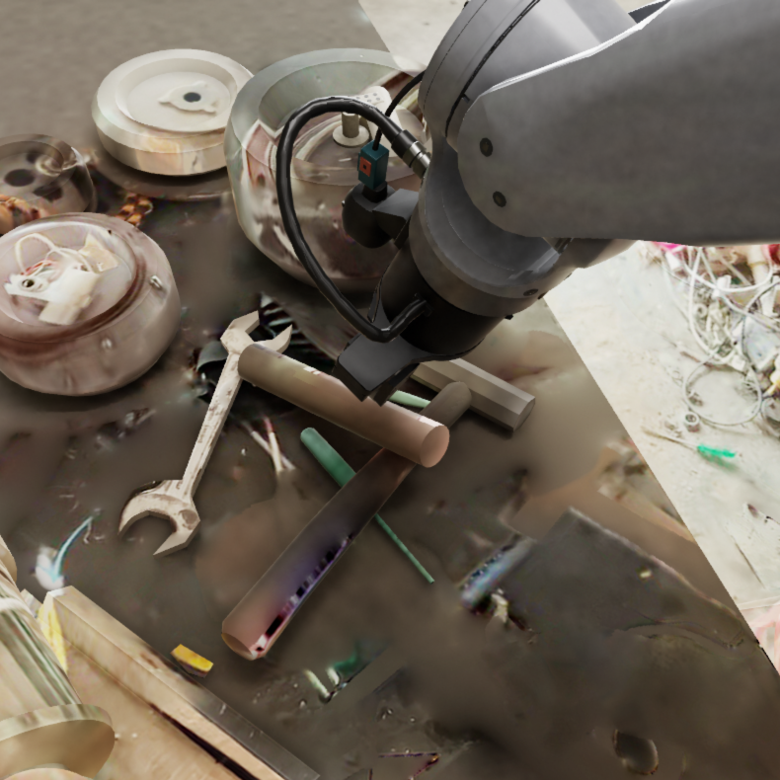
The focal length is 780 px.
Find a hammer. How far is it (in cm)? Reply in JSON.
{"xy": [306, 572], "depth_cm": 52.1}
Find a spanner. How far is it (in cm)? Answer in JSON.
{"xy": [163, 503], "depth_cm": 59.5}
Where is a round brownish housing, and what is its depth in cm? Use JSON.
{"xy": [119, 304], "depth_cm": 61.1}
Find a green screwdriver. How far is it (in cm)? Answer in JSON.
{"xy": [344, 472], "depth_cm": 60.8}
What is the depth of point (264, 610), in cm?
49.8
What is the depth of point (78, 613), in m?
0.517
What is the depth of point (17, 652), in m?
0.396
